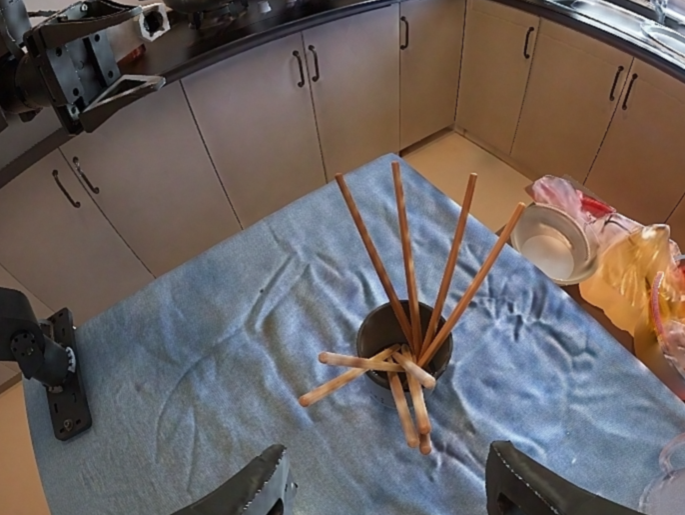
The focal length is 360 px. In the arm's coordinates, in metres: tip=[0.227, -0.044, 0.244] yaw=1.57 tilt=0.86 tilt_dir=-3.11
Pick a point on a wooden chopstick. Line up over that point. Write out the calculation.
Wooden chopstick: pixel (465, 297)
Where the gripper would land: (389, 472)
Error right in the image: about 0.061 m
Error up in the image: about 0.126 m
Image right, in the arm's axes = (cos(yaw), sin(yaw)) = (cos(1.57), sin(1.57)) = (0.001, 1.000)
Image up, in the arm's axes = (-sin(yaw), cos(yaw)) = (-1.000, 0.001)
Move = error right * image right + error up * image up = 0.061 * (0.001, 1.000) + 0.126 * (-1.000, 0.001) = (-0.126, 0.061) m
Target = tip + move = (0.227, -0.044) + (-0.126, 0.061) = (0.101, 0.017) m
Length of the move = sqrt((-0.126)^2 + 0.061^2) = 0.140 m
Lined up to begin with (within 0.02 m)? 0.140 >= 0.02, so no
